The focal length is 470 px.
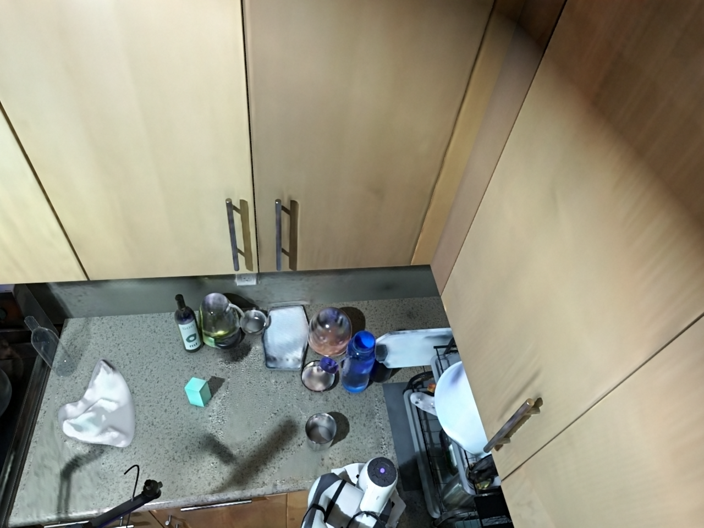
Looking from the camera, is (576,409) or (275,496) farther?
(275,496)

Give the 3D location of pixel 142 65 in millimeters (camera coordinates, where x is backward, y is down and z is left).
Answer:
(-699, -293, 310)

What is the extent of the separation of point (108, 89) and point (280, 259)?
45.2 cm

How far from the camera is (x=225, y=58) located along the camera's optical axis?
70.9 cm

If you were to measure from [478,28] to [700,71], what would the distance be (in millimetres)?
372

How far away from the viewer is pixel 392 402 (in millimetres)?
1557

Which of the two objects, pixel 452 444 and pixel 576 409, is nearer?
pixel 576 409

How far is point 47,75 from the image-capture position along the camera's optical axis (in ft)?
2.262

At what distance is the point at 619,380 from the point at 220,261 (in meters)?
0.798

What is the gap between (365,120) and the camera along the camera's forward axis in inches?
32.61

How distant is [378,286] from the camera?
5.761ft

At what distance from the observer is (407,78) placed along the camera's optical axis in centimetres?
77.8

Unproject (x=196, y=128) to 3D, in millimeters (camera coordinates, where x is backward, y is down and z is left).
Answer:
(-791, -227, 260)

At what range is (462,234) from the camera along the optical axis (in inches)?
38.51

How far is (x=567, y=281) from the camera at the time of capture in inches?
25.30

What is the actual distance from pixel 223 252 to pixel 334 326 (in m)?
0.606

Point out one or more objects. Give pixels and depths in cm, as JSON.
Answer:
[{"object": "white cloth", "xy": [104, 399], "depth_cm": 145.0}, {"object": "pinkish-brown dome", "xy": [328, 322], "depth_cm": 154.6}, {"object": "green box", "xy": [197, 391], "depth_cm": 139.6}, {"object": "silvery-white rectangular slab", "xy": [282, 347], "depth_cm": 163.8}, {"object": "blue water bottle", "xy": [351, 378], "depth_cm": 148.8}]

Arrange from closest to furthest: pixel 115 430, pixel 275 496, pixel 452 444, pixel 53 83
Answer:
pixel 53 83 → pixel 452 444 → pixel 115 430 → pixel 275 496
